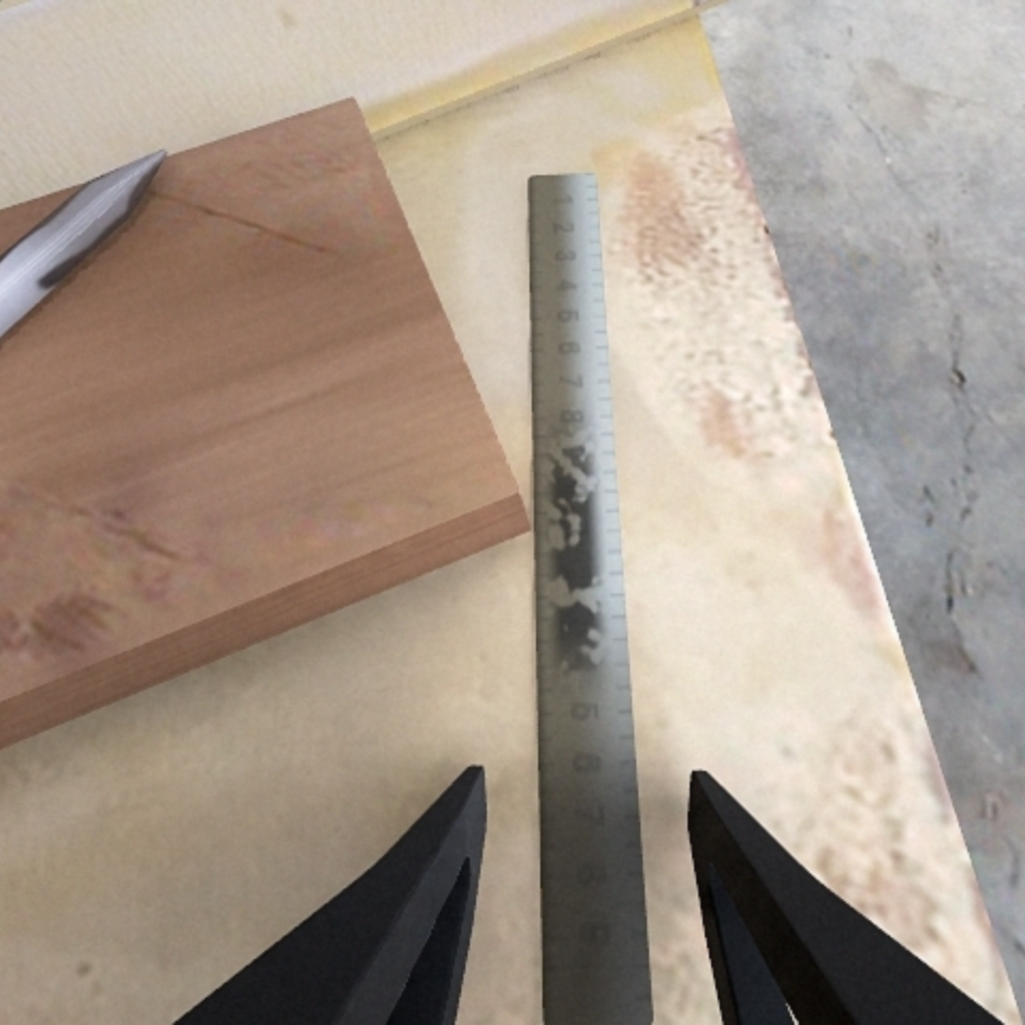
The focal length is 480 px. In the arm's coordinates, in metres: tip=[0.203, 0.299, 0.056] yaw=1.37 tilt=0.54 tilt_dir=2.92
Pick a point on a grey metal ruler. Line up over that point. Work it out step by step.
Grey metal ruler: pixel (577, 423)
Spot straight below the gripper: (586, 788)
Gap right in the image: about -0.001 m
Gap up in the image: about 0.082 m
Image right, in the arm's axes = (cos(yaw), sin(yaw)) = (cos(1.37), sin(1.37)) = (0.199, 0.980)
Image up, in the arm's axes = (-sin(yaw), cos(yaw)) = (-0.980, 0.199)
Move = gap right * image right + gap up * image up = -0.001 * (0.199, 0.980) + 0.082 * (-0.980, 0.199) = (-0.081, 0.015) m
Target = tip + move = (0.203, 0.299) + (-0.081, 0.015) = (0.122, 0.314) m
Distance to move = sqrt((-0.081)^2 + 0.015^2) = 0.082 m
Lined up already (within 0.02 m)? 0.082 >= 0.02, so no
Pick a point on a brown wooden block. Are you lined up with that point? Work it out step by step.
Brown wooden block: pixel (197, 434)
Spot straight below the gripper: (586, 788)
Gap right in the image: about -0.074 m
Gap up in the image: about 0.067 m
Image right, in the arm's axes = (cos(yaw), sin(yaw)) = (cos(1.37), sin(1.37)) = (0.199, 0.980)
Image up, in the arm's axes = (-sin(yaw), cos(yaw)) = (-0.980, 0.199)
Move = gap right * image right + gap up * image up = -0.074 * (0.199, 0.980) + 0.067 * (-0.980, 0.199) = (-0.080, -0.059) m
Target = tip + move = (0.203, 0.299) + (-0.080, -0.059) = (0.123, 0.240) m
Distance to move = sqrt((-0.080)^2 + (-0.059)^2) = 0.099 m
Lined up (within 0.02 m)? 0.099 >= 0.02, so no
